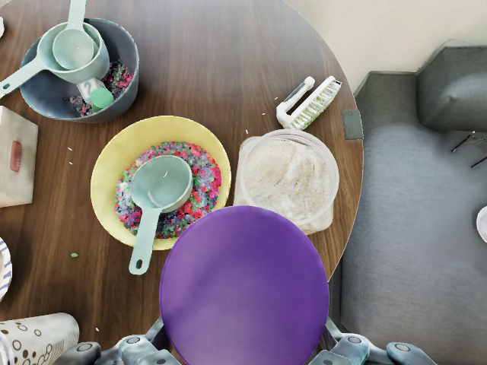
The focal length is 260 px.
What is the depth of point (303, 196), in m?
0.26
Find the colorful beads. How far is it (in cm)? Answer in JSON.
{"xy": [206, 192], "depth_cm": 35.6}
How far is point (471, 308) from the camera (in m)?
0.90
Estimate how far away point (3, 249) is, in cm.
33.7
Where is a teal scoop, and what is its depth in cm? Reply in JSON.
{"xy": [164, 192], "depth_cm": 35.9}
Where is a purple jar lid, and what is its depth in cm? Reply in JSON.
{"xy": [262, 290], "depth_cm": 13.8}
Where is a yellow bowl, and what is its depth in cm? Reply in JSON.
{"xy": [102, 182], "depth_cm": 33.4}
